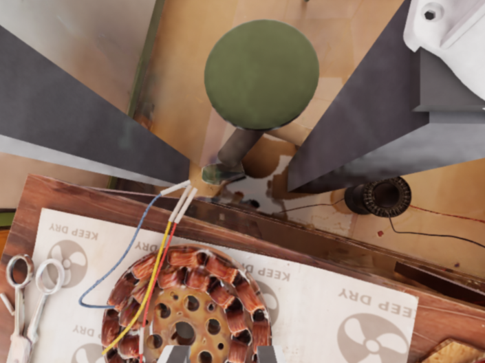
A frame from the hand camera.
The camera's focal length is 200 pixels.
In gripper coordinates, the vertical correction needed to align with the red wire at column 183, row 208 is 9.0 cm up.
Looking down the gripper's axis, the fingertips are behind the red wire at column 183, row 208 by 2.5 cm.
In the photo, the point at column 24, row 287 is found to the left of the gripper.
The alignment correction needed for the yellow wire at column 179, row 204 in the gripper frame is 3.7 cm left and 9.3 cm up.
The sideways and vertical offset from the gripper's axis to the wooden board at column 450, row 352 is 16.7 cm right and 1.7 cm down.
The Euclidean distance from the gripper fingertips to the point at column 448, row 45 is 26.9 cm.
